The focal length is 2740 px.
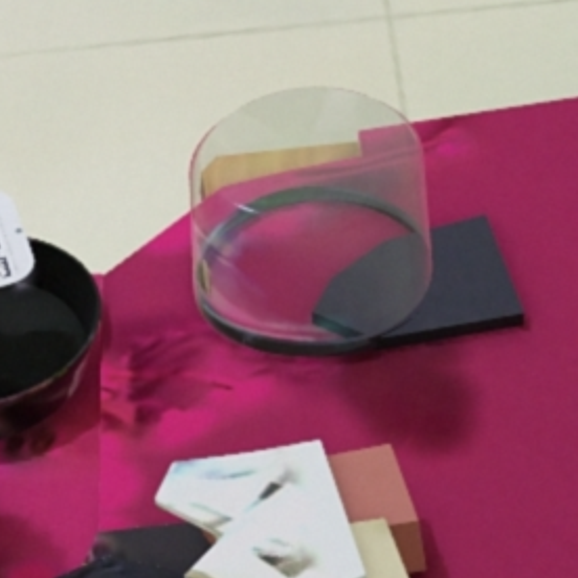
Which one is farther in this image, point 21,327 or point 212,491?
point 21,327

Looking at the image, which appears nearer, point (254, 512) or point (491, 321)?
point (254, 512)

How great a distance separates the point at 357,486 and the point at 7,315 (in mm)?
366

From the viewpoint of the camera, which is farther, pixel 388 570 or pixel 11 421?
pixel 11 421

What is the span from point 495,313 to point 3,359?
14.22 inches

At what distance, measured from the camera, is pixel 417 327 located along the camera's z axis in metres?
1.96

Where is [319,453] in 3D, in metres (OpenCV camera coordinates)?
(0.020, 0.108, 1.796)

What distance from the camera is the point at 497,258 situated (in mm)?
2007

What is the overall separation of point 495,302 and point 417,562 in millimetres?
248

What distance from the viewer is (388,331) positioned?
6.424 feet

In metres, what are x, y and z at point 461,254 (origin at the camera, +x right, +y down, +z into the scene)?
(0.127, -0.025, 2.011)

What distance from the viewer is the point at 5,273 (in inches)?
74.75

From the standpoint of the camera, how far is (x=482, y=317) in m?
1.97

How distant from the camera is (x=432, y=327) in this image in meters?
1.96

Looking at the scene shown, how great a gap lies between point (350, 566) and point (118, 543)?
0.19m

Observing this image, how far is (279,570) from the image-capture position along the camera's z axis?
68.01 inches

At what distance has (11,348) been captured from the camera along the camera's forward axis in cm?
201.1
